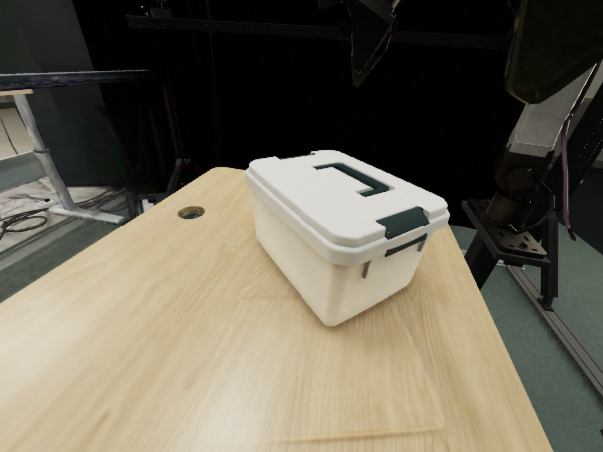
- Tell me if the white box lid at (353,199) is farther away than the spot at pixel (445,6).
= no
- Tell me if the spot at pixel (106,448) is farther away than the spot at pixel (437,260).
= no
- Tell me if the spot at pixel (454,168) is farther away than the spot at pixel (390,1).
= yes
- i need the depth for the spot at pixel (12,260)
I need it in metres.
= 1.224
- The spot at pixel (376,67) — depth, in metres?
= 1.382
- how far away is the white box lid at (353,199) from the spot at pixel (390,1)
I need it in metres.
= 0.361
